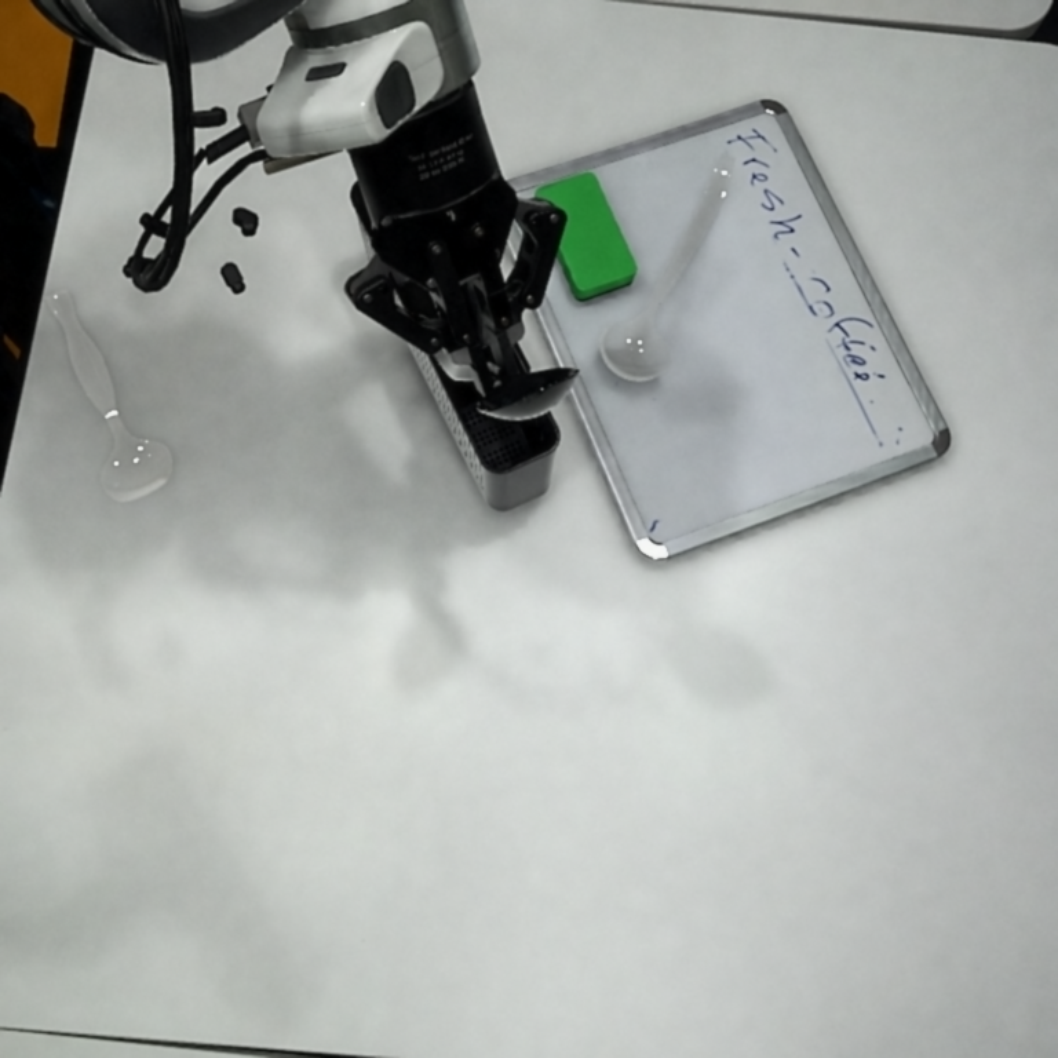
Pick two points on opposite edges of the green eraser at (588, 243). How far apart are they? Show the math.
Physical size ≈ 10.5 cm
Endpoints: (561, 180), (610, 291)
Size in pixels = √((610 - 561)² + (291 - 180)²) = 121 px
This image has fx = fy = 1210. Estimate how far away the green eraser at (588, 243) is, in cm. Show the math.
Distance = focal length · physical size / size in pixels = 1210 · 10.5 / 121 = 105.0 cm
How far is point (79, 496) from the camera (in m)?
0.969
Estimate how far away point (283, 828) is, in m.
0.906
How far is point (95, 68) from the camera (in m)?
1.077
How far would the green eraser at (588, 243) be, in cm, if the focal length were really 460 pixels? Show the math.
Distance = focal length · physical size / size in pixels = 460 · 10.5 / 121 = 39.9 cm
